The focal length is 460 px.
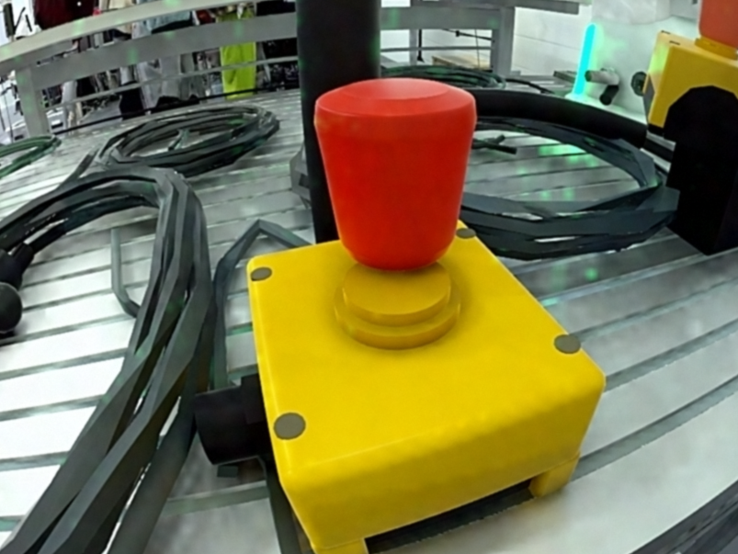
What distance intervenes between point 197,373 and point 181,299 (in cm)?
2.6

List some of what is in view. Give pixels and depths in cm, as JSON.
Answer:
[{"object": "emergency stop box", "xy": [365, 355], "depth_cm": 9.9}]

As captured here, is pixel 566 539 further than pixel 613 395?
No

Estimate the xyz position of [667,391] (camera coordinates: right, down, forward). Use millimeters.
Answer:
(103, 42, 135)

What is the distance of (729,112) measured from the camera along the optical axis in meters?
0.159

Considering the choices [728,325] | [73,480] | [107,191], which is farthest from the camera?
[107,191]

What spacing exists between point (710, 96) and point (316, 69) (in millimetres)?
176

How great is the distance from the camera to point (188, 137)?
420mm

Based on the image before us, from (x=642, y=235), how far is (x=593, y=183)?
0.108 meters

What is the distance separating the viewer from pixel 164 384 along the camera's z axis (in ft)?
0.387

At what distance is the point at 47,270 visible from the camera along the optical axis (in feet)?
0.765

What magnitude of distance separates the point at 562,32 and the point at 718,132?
8.249ft

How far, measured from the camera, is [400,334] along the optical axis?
0.098m

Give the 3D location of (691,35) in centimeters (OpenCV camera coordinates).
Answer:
(26.5, -21.0, 28.7)

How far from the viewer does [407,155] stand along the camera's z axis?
89mm

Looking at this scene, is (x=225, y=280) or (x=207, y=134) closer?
(x=225, y=280)

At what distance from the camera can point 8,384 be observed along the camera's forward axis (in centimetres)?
15.9

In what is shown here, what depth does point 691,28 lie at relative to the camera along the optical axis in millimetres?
289
